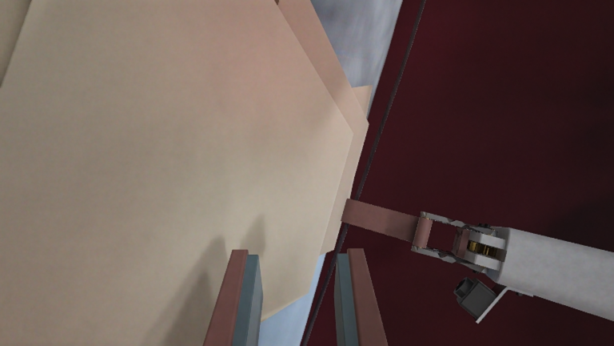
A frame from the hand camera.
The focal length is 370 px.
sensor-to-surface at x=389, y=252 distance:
58.4cm
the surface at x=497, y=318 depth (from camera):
54.5cm
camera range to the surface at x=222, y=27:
9.0cm
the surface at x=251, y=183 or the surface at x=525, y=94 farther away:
The surface at x=525, y=94
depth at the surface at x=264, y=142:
13.0cm
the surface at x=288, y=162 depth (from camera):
15.7cm
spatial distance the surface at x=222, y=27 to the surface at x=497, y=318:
60.0cm
